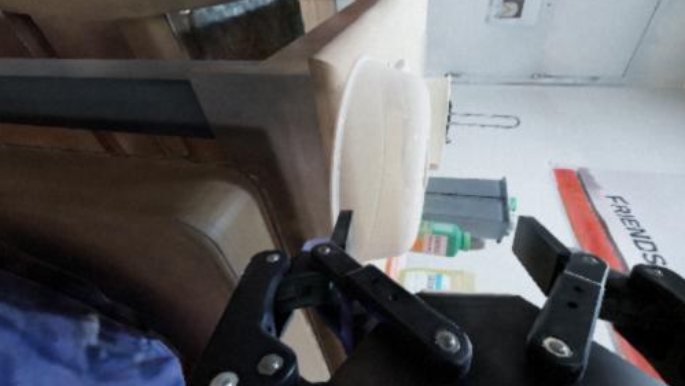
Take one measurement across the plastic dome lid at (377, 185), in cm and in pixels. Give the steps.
Actual size ≈ 16.4 cm
Opposite edges: (370, 260), (389, 65)
Size in pixels = √((389 - 370)² + (260 - 65)²) = 196 px
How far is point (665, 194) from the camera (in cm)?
133.1
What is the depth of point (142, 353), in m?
0.253
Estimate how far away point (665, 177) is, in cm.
140.8
